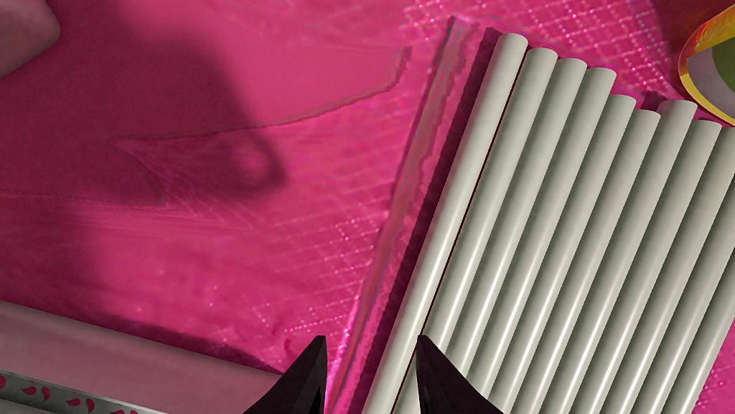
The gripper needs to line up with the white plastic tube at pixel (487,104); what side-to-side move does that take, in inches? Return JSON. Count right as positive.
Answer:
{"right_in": 2.7}
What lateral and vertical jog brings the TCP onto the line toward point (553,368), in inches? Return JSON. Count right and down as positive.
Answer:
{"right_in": 4.6, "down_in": 3.3}
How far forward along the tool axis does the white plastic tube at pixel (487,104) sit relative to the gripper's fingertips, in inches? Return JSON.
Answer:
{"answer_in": 4.5}
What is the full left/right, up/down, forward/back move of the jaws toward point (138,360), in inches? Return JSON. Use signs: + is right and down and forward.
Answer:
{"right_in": -5.7, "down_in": 3.0, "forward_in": 2.7}
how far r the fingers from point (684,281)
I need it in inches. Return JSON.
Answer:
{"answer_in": 8.4}
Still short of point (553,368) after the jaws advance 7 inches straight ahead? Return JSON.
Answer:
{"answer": false}
